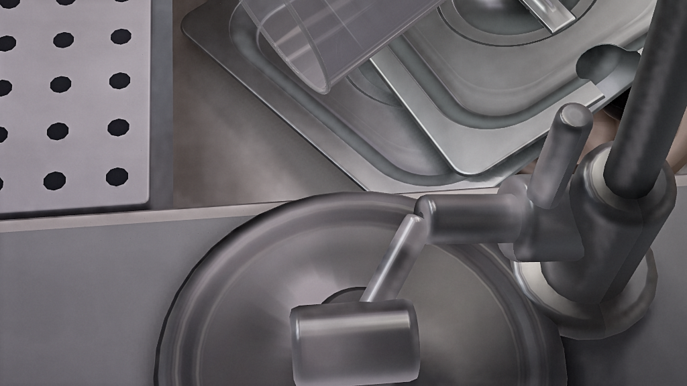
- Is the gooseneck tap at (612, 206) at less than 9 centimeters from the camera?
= nope
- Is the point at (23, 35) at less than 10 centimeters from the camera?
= nope
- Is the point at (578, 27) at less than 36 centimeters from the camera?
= nope
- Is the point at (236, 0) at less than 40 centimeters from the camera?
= nope
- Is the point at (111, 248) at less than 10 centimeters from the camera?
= nope
